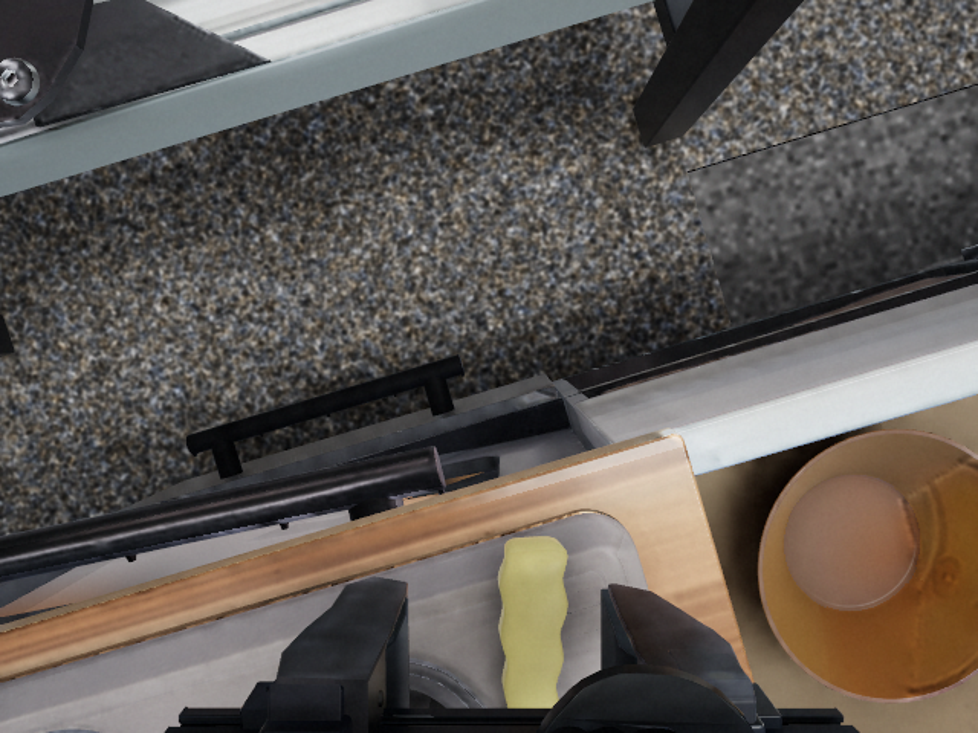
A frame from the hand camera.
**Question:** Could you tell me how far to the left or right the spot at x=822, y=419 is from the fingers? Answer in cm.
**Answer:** right: 8.0 cm

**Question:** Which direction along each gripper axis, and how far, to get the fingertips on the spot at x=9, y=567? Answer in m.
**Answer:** left: 0.150 m; down: 0.013 m; forward: 0.098 m

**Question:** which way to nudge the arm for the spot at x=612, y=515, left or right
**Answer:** right

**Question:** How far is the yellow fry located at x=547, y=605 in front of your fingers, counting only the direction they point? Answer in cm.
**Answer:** 1.9 cm

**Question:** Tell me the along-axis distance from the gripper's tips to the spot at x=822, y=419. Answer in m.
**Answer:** 0.052 m

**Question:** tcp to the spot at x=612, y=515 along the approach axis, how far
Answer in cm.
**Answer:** 4.4 cm

